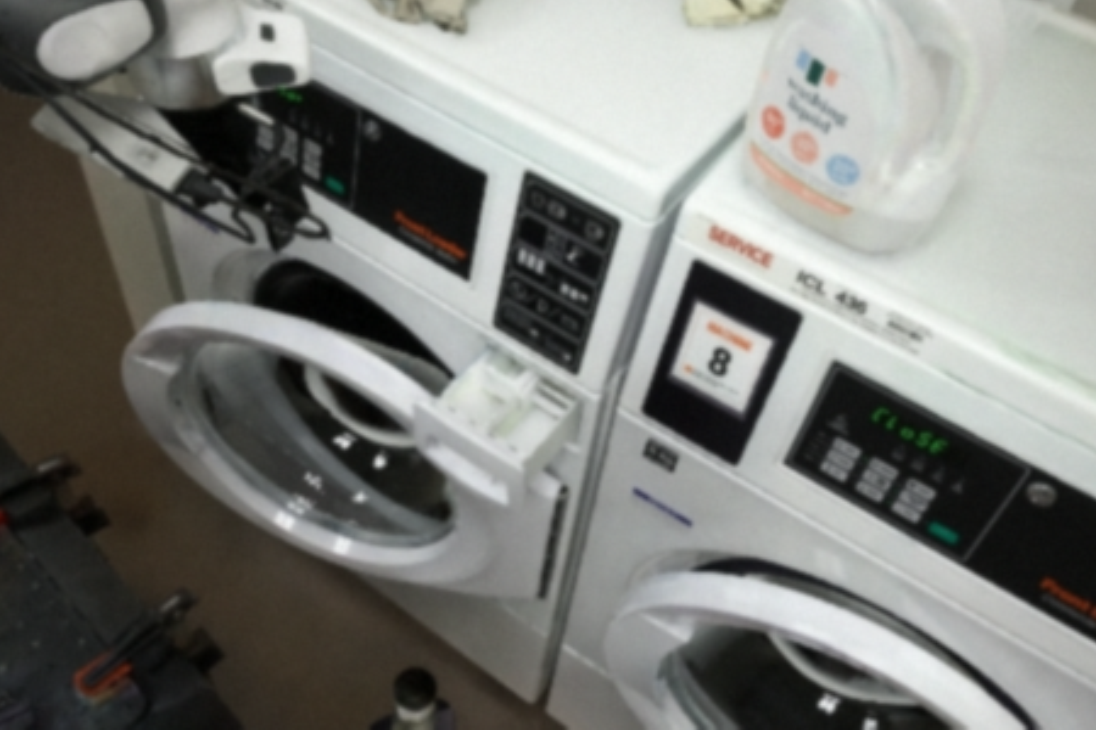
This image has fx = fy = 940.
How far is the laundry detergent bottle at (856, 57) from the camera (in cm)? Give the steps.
Physical size ≈ 18.1 cm
Opposite edges: (774, 22), (988, 114)
Apparent size = sqrt((988 - 774)^2 + (114 - 22)^2) = 233 px
Depth = focal length * physical size / apparent size = 940 * 18.1 / 233 = 73.0 cm
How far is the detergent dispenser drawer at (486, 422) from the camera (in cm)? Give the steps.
Physical size ≈ 13.5 cm
Opposite edges: (440, 394), (550, 461)
Apparent size = sqrt((550 - 440)^2 + (461 - 394)^2) = 129 px
Depth = focal length * physical size / apparent size = 940 * 13.5 / 129 = 98.4 cm
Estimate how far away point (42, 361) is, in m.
1.89
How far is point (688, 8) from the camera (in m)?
1.03
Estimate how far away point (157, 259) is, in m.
1.45
